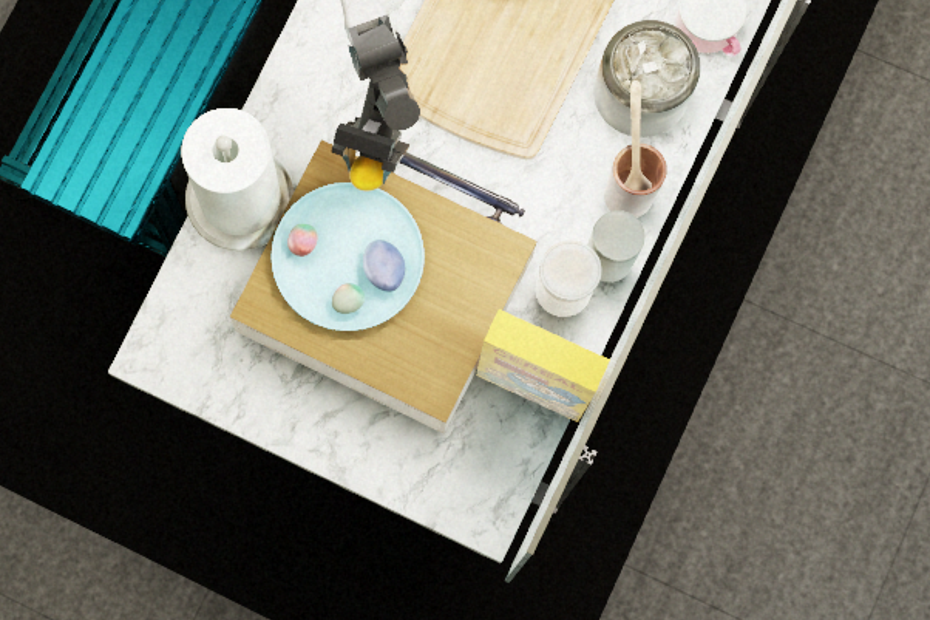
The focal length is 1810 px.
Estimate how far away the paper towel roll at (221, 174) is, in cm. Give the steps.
Real span ~ 13.7 cm
Edge pixels: (191, 185), (273, 158)
Span in the image = sqrt((273 - 191)**2 + (185 - 158)**2) = 86 px
Distance from the camera = focal length * real span / span in the image = 1810 * 13.7 / 86 = 288.3 cm
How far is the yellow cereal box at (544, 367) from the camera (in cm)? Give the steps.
Real span ~ 18.7 cm
Edge pixels: (483, 340), (596, 391)
Span in the image = sqrt((596 - 483)**2 + (391 - 340)**2) = 124 px
Distance from the camera = focal length * real span / span in the image = 1810 * 18.7 / 124 = 273.0 cm
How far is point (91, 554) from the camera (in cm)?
372.5
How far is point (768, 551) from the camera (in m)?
3.66
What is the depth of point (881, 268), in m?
3.78
